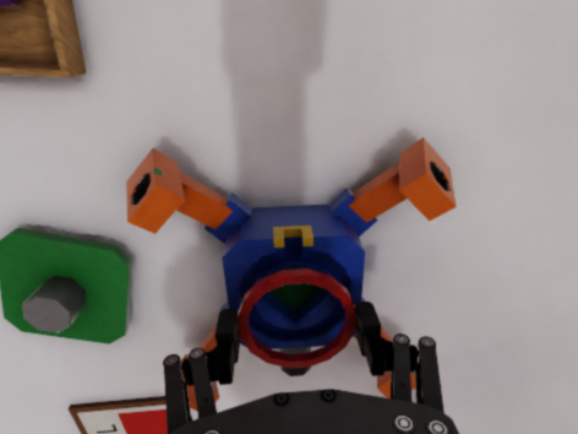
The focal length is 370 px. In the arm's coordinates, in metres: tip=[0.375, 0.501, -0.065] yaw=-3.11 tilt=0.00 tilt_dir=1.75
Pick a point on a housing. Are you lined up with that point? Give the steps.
Housing: pixel (339, 256)
Going straight down, the gripper lands at: (293, 283)
Offset right in the image ≈ 0.023 m
Offset up in the image ≈ 0.023 m
Image right, in the arm's axes = (cos(yaw), sin(yaw)) = (cos(-3.11), sin(-3.11)) = (-1.000, -0.032)
Image up, in the arm's axes = (-sin(yaw), cos(yaw)) = (0.032, -1.000)
Move = offset right * image right + offset up * image up = 0.023 * (-1.000, -0.032) + 0.023 * (0.032, -1.000) = (-0.022, -0.024) m
Target = tip + move = (0.375, 0.501) + (-0.022, -0.024) = (0.353, 0.477) m
Length of the move = sqrt((-0.022)^2 + (-0.024)^2) = 0.033 m
Lined up (within 0.02 m)? 0.033 >= 0.02, so no
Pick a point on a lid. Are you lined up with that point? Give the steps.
Lid: pixel (53, 292)
Going straight down, the gripper lands at: (293, 283)
Offset right in the image ≈ -0.129 m
Offset up in the image ≈ 0.004 m
Image right, in the arm's axes = (cos(yaw), sin(yaw)) = (cos(-3.11), sin(-3.11)) = (-1.000, -0.032)
Image up, in the arm's axes = (-sin(yaw), cos(yaw)) = (0.032, -1.000)
Move = offset right * image right + offset up * image up = -0.129 * (-1.000, -0.032) + 0.004 * (0.032, -1.000) = (0.129, 0.000) m
Target = tip + move = (0.375, 0.501) + (0.129, 0.000) = (0.504, 0.501) m
Length of the move = sqrt(0.129^2 + 0.000^2) = 0.129 m
Lined up (within 0.02 m)? 0.129 >= 0.02, so no
